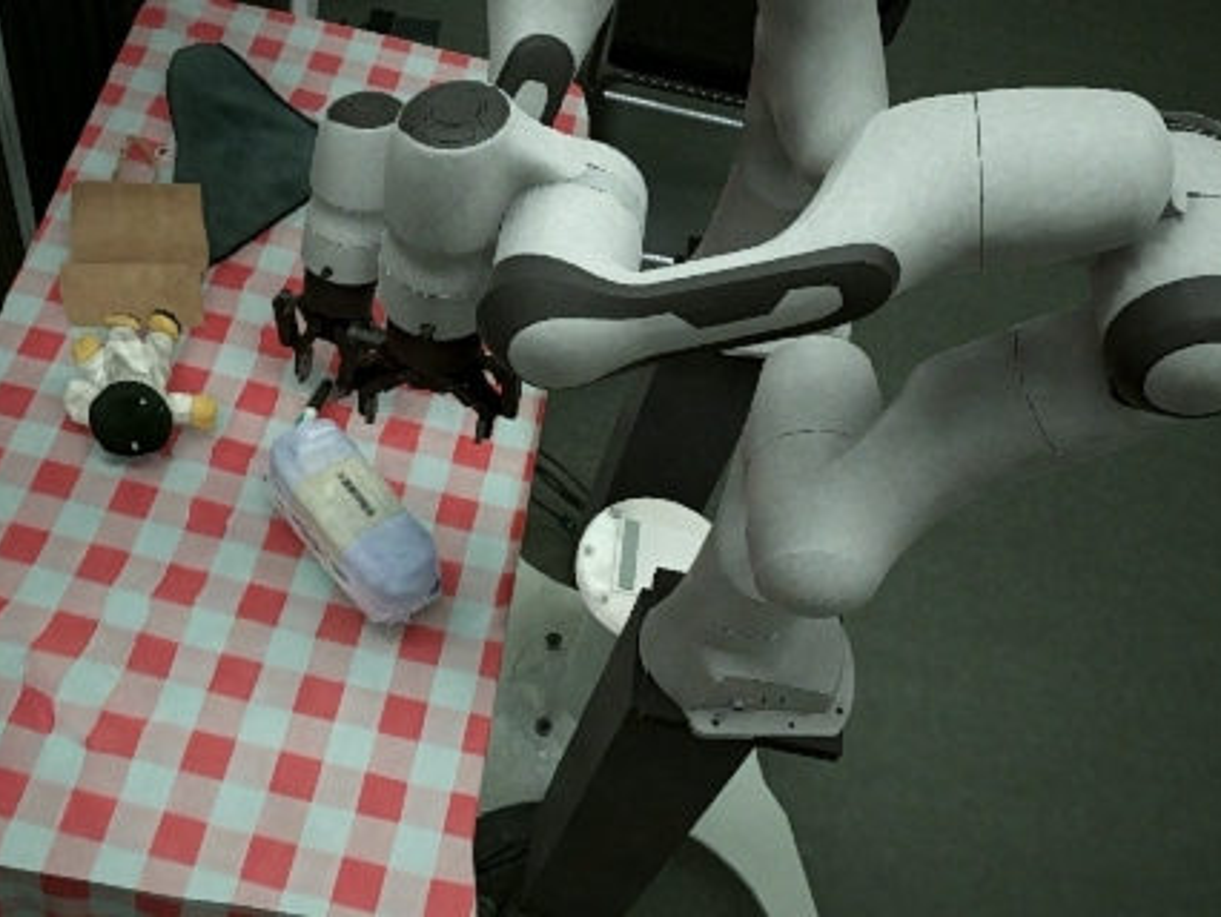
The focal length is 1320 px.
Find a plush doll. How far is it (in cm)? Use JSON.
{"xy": [139, 394], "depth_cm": 134.9}
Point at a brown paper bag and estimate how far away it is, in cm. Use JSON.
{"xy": [113, 270], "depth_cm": 151.1}
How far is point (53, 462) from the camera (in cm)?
137.8
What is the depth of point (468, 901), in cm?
118.8
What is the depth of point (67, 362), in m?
1.452
